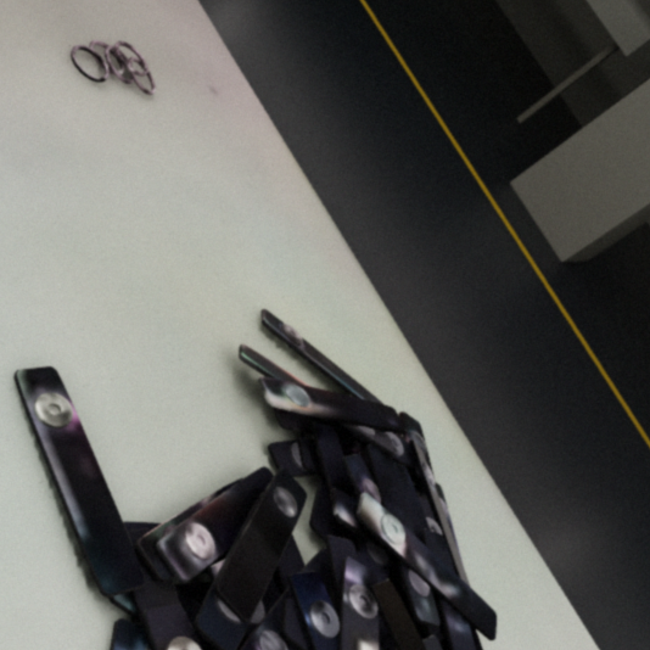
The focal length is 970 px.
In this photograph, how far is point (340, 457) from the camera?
472 mm

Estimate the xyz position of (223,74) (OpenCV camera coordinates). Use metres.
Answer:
(-0.071, -0.171, 0.668)

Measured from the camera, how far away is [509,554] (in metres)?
0.59

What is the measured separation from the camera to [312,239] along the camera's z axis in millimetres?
629

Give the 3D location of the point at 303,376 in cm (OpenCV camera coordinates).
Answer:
(-1.2, 2.9, 52.2)

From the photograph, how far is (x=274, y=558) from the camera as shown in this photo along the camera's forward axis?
0.38 meters

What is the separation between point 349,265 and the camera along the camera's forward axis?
2.133ft

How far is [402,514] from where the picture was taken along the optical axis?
460 millimetres

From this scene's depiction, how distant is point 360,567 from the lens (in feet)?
1.31

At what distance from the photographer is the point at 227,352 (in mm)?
478

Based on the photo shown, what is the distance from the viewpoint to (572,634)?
1.949 ft

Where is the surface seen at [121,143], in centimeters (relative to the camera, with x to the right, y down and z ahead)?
(-10.9, -9.6, 51.4)
